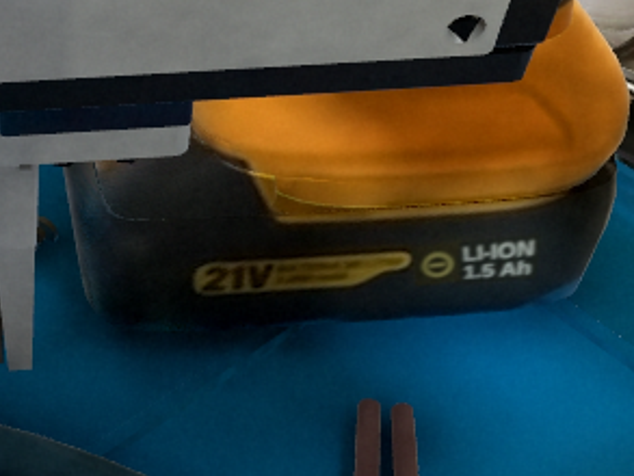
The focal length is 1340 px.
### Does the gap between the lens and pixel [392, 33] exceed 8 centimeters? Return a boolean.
True

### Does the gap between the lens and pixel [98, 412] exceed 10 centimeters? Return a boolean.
True

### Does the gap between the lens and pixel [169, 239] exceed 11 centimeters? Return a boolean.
True

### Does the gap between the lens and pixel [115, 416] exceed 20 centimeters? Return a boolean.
True

